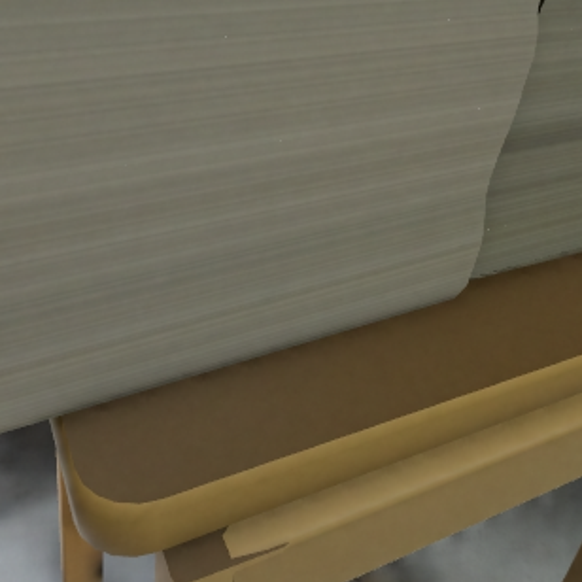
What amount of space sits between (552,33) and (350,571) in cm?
17.9

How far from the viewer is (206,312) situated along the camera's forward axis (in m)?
0.206

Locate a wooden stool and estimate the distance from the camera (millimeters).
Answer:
(560, 401), 253 millimeters

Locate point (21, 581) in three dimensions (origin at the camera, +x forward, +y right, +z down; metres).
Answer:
(0.732, -0.251, 0.271)

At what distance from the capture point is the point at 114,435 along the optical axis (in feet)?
0.679

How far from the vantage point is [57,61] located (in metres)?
0.146

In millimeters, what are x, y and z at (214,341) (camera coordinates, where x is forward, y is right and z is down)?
(216, -22, 14)

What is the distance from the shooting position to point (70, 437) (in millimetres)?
206

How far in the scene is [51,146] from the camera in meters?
0.155

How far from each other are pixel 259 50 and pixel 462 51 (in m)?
0.062

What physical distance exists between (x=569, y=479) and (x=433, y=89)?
0.530 ft

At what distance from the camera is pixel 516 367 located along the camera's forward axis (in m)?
0.236

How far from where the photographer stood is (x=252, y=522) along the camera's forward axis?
0.694 feet

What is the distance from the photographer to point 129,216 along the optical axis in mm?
173
